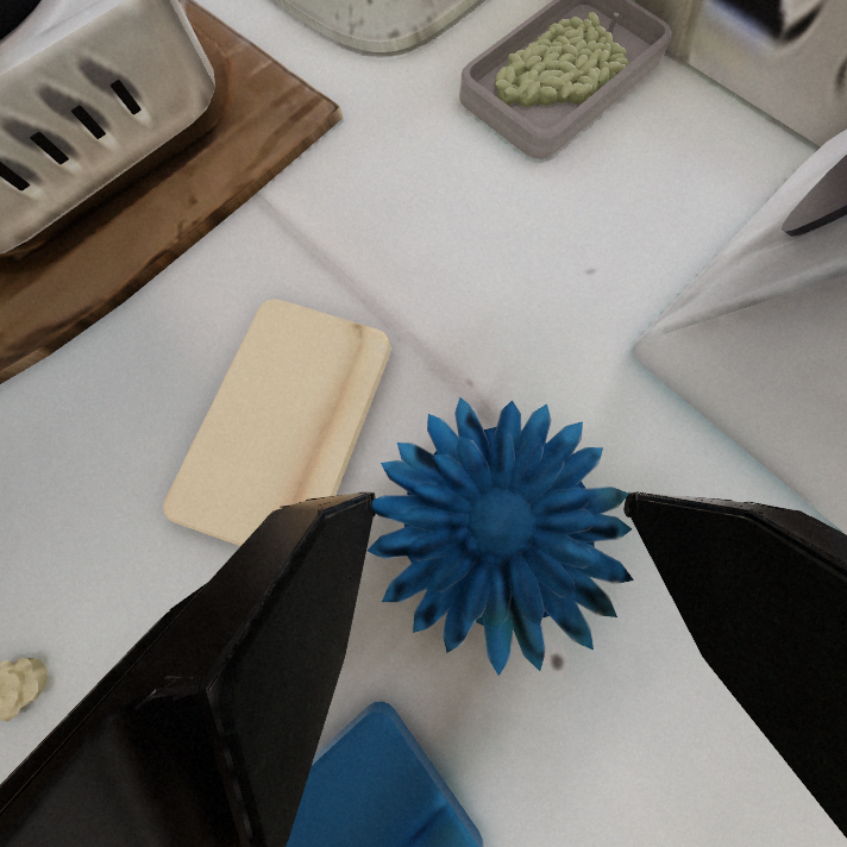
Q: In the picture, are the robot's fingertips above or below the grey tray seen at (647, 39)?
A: In the picture, the robot's fingertips are below the grey tray seen at (647, 39).
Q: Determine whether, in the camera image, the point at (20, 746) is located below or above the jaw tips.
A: The point at (20, 746) appears below the jaw tips in the camera image.
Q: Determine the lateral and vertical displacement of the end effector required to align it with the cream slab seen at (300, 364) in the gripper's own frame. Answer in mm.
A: Go 68 mm to the left and 25 mm up.
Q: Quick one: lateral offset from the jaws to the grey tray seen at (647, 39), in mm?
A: I'd say 91 mm to the right.
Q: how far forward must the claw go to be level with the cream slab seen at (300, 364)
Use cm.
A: Around 6.0 cm forward.
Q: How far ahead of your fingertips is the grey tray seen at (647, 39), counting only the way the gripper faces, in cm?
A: 15.3 cm along the approach axis.
